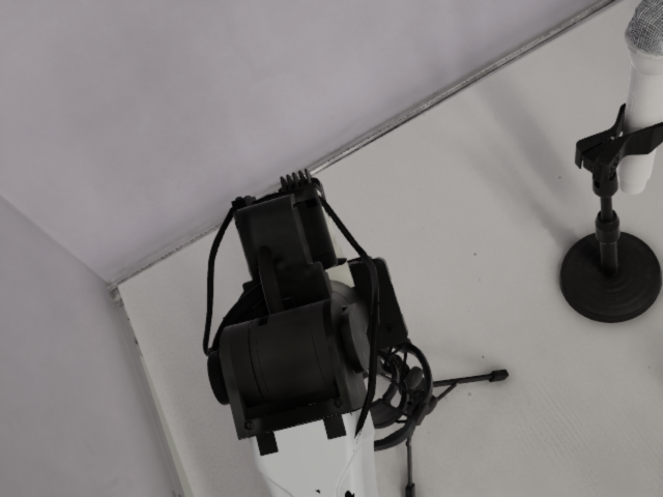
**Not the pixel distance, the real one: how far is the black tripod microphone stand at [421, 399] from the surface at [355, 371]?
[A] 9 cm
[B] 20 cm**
B

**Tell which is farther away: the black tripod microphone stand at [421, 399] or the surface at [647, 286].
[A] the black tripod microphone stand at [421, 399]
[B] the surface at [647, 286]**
B

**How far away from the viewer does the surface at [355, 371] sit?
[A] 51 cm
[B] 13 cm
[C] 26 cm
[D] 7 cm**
A

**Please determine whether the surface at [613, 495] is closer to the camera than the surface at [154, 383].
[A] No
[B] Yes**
B

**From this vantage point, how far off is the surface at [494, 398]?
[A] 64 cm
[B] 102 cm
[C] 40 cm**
B

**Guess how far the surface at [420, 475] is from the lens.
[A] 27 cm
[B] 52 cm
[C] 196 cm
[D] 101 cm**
D

